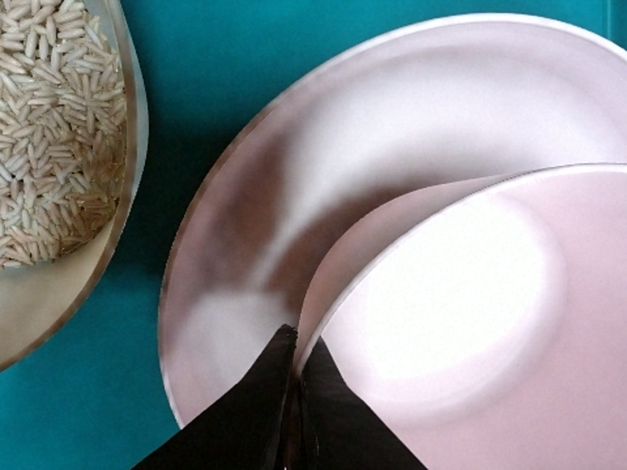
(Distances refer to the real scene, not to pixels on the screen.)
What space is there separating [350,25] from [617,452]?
156mm

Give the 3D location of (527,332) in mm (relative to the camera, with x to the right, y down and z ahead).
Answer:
(84, 39, 133)

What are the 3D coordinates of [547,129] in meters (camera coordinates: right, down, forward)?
(0.079, -0.036, 0.115)

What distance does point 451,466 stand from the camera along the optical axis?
12.0 centimetres

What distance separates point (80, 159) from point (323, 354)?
0.08m

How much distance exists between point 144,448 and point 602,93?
0.20 m

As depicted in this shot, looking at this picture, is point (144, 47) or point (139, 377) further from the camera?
point (139, 377)

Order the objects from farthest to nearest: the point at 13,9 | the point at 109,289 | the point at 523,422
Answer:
the point at 523,422 → the point at 109,289 → the point at 13,9

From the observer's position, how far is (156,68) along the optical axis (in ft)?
0.29

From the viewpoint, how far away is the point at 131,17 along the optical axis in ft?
0.27

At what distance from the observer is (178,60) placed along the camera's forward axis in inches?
3.46

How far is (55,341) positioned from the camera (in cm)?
10.3

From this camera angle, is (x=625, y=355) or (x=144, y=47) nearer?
(x=144, y=47)

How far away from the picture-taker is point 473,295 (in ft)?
0.41

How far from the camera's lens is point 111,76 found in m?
0.08

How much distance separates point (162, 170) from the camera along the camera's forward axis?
0.10 meters

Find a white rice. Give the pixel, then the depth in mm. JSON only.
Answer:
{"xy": [97, 146], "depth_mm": 80}

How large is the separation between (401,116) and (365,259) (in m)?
0.06
